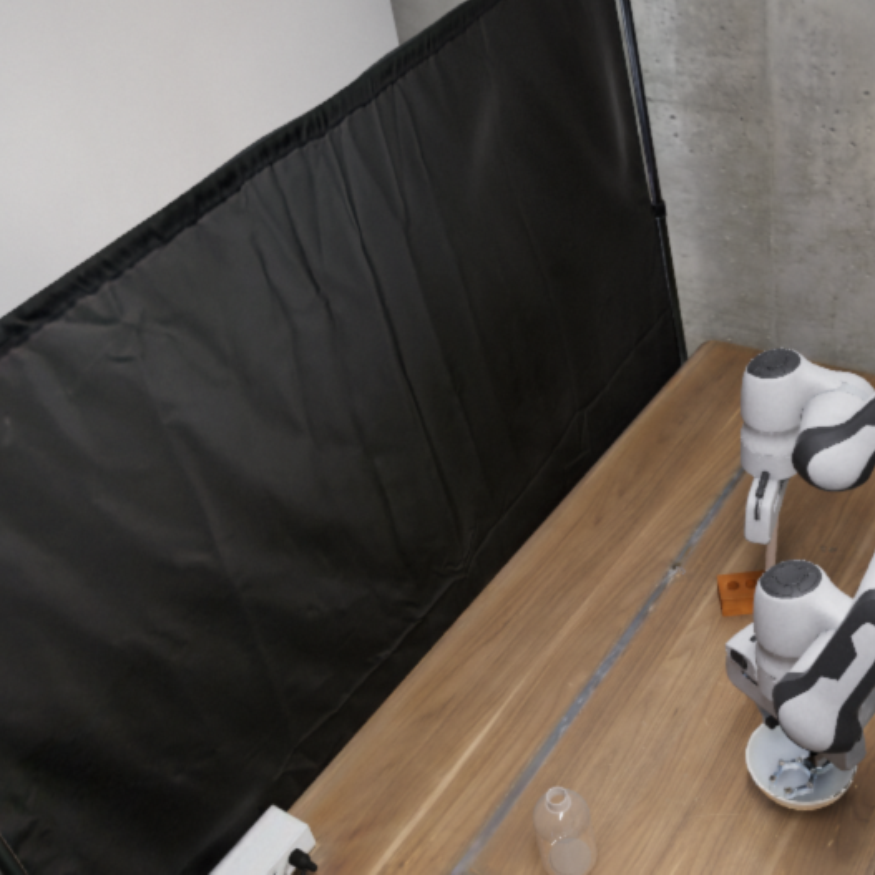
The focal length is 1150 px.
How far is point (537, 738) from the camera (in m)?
1.656
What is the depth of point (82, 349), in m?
1.168
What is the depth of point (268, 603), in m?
1.474
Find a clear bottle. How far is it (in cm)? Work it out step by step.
Pixel: (558, 839)
Edges: (536, 837), (592, 826)
Span in the image = √((592 - 536)² + (837 - 826)²) = 57 px
True span ≈ 7.1 cm
Depth = focal length · true span / span in the image = 1150 · 7.1 / 57 = 143.2 cm
